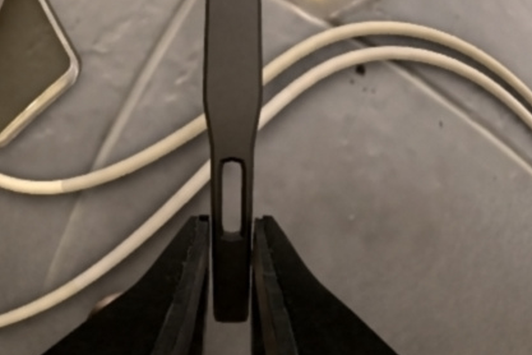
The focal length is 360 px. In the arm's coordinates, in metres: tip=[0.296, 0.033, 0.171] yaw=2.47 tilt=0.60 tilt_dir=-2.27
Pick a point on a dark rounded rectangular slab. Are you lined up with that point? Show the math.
Dark rounded rectangular slab: pixel (24, 82)
Going straight down, the gripper lands at: (230, 193)
Error right in the image: about -0.145 m
Error up in the image: about 0.071 m
Image right, in the arm's axes = (cos(yaw), sin(yaw)) = (cos(2.47), sin(2.47)) = (-0.783, 0.622)
Image up, in the arm's axes = (-sin(yaw), cos(yaw)) = (-0.622, -0.783)
Move = error right * image right + error up * image up = -0.145 * (-0.783, 0.622) + 0.071 * (-0.622, -0.783) = (0.069, -0.146) m
Goal = tip + move = (0.296, 0.033) + (0.069, -0.146) = (0.365, -0.113) m
Distance to move = sqrt(0.069^2 + (-0.146)^2) = 0.161 m
Lined up (within 0.02 m)? 0.161 >= 0.02, so no
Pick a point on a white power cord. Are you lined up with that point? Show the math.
White power cord: pixel (87, 181)
Going straight down, the gripper lands at: (230, 193)
Error right in the image: about -0.088 m
Error up in the image: about 0.005 m
Image right, in the arm's axes = (cos(yaw), sin(yaw)) = (cos(2.47), sin(2.47)) = (-0.783, 0.622)
Image up, in the arm's axes = (-sin(yaw), cos(yaw)) = (-0.622, -0.783)
Move = error right * image right + error up * image up = -0.088 * (-0.783, 0.622) + 0.005 * (-0.622, -0.783) = (0.066, -0.059) m
Goal = tip + move = (0.296, 0.033) + (0.066, -0.059) = (0.362, -0.026) m
Distance to move = sqrt(0.066^2 + (-0.059)^2) = 0.089 m
Lined up (within 0.02 m)? 0.089 >= 0.02, so no
